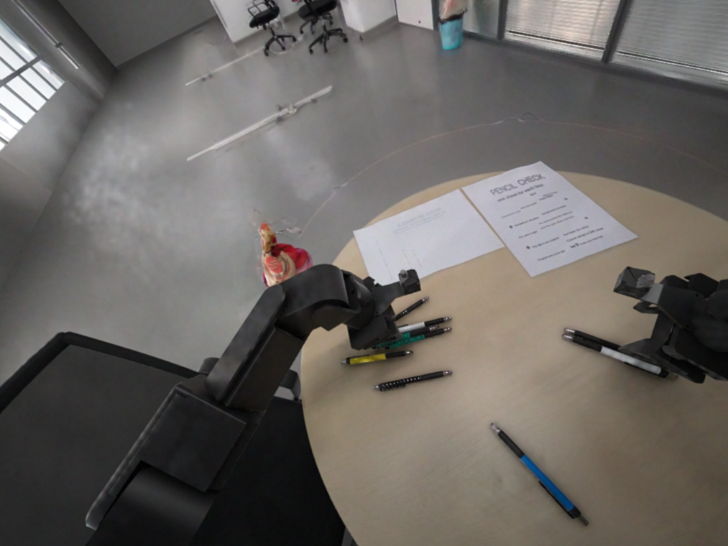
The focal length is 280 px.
Q1. Range to the white paper sheet at (430, 245)? Measure in cm. Roughly is fine.
A1. about 67 cm

Q2. I'm trying to tell which is farther from the camera, the black writing instrument at (400, 383) or the point at (689, 167).
A2. the point at (689, 167)

Q3. which one is more distant the point at (264, 471) or the blue writing instrument at (528, 463)
A3. the point at (264, 471)

Q4. From the viewpoint of this shot, is the point at (380, 165) under 430 cm away?
A4. yes

Q5. I want to know how far the point at (407, 235) is from the camera. Measure in cm. Roughly is fine.
A5. about 71 cm

Q6. I want to know how far the point at (437, 397) is from the camera. Measure in cm. Roughly is fine.
A6. about 49 cm

